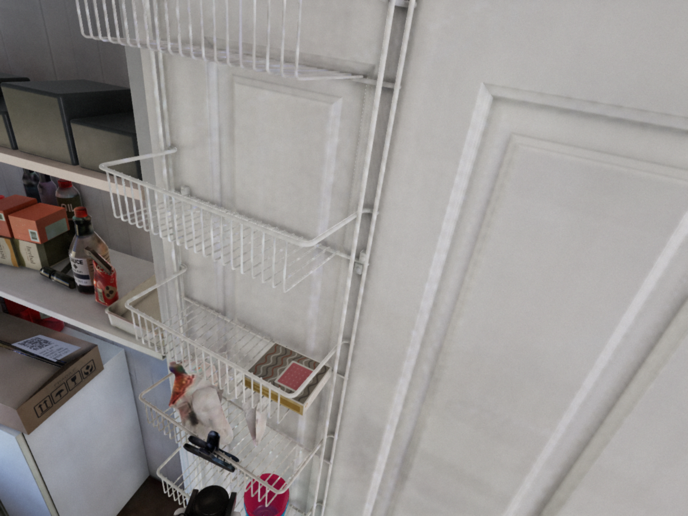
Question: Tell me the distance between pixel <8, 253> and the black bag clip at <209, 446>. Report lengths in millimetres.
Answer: approximately 930 mm

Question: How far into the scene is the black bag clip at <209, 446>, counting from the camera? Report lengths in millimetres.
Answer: approximately 560 mm

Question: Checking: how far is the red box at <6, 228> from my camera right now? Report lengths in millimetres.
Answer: approximately 1037 mm

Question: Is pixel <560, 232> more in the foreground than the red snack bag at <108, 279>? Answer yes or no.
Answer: yes

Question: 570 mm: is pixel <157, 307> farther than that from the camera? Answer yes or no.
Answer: yes

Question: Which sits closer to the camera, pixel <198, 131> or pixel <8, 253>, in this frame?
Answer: pixel <198, 131>

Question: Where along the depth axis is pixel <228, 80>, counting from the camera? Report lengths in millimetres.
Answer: approximately 469 mm

